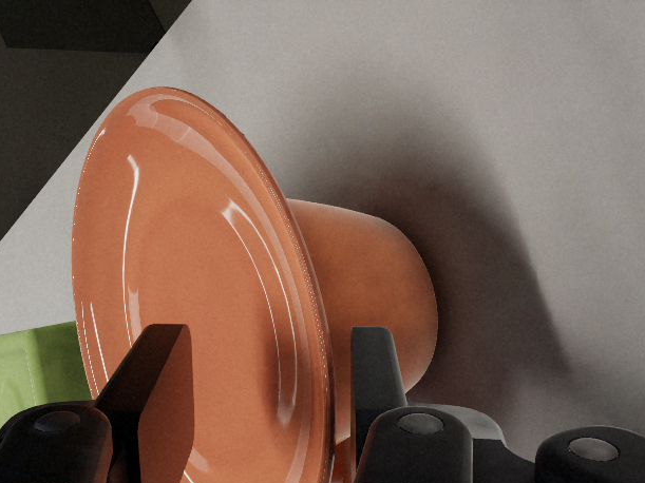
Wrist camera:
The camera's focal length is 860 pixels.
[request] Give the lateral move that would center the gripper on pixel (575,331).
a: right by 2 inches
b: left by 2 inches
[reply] a: right by 2 inches
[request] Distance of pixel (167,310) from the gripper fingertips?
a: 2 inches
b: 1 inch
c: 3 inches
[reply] a: 2 inches
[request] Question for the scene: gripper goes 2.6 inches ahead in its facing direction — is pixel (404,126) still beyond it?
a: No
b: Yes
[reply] a: No
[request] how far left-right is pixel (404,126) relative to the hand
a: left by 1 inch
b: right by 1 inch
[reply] b: right by 1 inch
